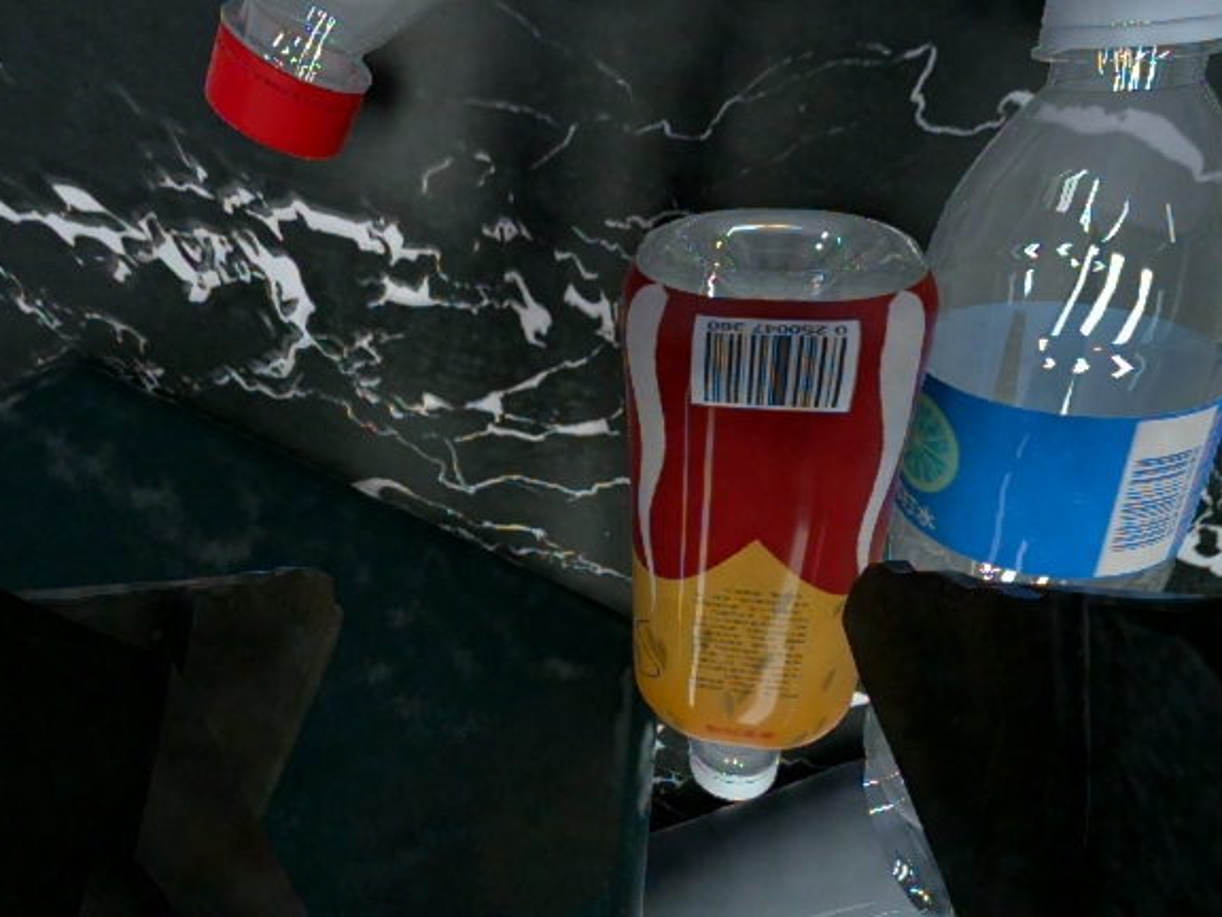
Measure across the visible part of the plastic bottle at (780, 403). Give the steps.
Physical size ~ 14.3 cm
Edges: (780, 210), (780, 750)
Size in pixels = 750 - 210 = 540 px
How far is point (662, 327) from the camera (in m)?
0.157
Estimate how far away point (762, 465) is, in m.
0.167
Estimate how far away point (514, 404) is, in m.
0.248
